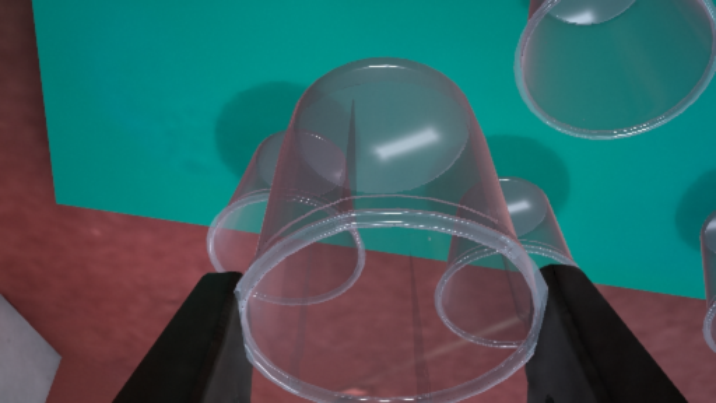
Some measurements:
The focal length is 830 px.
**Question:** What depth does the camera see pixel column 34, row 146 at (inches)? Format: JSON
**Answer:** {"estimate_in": 9.9}

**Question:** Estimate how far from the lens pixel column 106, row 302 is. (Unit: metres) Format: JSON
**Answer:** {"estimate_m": 0.300}

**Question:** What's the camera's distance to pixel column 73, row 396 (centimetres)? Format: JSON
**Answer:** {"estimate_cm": 34.3}

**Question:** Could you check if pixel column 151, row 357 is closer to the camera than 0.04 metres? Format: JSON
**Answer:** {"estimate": false}

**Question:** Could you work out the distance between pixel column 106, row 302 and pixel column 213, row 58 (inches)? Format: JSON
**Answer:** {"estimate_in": 4.8}

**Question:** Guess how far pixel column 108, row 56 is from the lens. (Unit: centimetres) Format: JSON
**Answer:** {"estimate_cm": 22.0}

